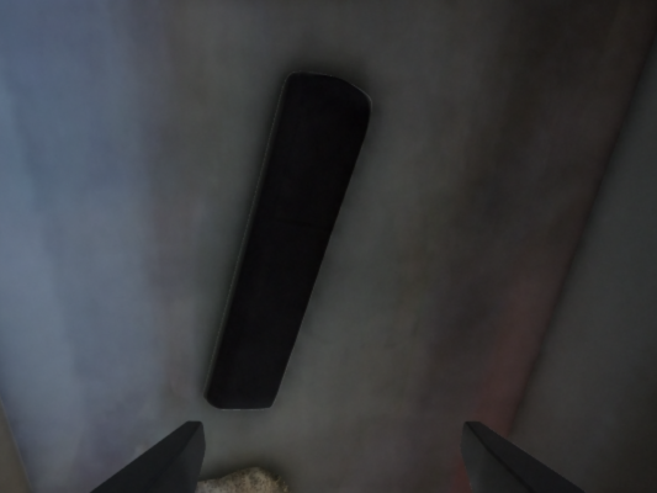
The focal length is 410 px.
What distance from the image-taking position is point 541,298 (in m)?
0.353

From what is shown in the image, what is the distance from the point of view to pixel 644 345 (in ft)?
0.977

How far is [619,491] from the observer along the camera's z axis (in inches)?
12.76

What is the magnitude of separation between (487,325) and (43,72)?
336 millimetres

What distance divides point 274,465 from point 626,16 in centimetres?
39.8

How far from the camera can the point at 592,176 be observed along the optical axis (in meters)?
0.311

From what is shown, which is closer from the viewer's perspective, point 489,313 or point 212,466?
point 212,466

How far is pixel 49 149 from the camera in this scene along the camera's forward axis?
18.2 centimetres

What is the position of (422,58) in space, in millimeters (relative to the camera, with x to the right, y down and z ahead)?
(51, -103, 225)

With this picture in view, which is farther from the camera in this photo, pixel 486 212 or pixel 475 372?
pixel 475 372

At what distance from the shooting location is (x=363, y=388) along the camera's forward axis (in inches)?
12.72

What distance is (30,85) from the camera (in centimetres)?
17.0

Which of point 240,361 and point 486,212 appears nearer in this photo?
point 240,361

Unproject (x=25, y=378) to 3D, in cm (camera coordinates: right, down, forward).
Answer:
(-16.8, 7.3, 22.4)

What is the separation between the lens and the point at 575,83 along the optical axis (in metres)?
0.268

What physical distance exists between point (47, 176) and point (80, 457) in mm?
184

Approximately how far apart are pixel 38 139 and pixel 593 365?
40.3cm
